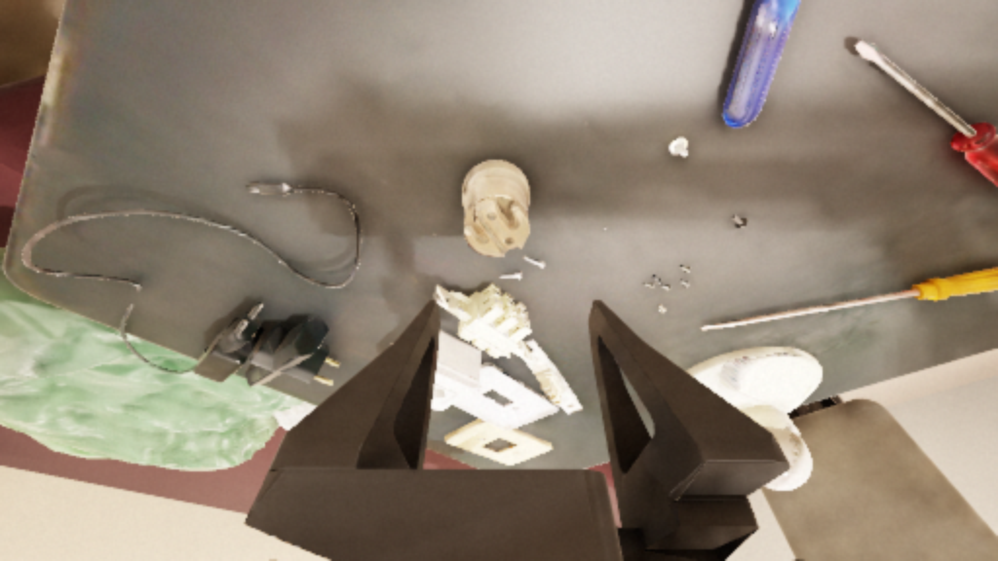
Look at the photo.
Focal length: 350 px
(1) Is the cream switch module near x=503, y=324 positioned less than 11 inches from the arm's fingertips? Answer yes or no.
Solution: Yes.
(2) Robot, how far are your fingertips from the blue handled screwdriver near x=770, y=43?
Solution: 6.3 inches.
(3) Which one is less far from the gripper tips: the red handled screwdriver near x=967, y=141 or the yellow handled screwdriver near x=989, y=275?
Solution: The red handled screwdriver.
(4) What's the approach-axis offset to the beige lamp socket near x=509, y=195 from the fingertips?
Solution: 2.4 inches.
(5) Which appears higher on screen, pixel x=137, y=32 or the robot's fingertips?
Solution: Pixel x=137, y=32.
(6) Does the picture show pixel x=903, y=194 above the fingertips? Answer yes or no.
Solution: Yes.
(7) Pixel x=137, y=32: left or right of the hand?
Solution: Left.
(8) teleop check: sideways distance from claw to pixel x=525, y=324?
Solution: Right: 0.5 inches.
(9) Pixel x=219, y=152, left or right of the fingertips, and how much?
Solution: Left: 6.5 inches.
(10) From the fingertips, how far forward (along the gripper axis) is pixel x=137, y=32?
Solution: 3.7 inches.
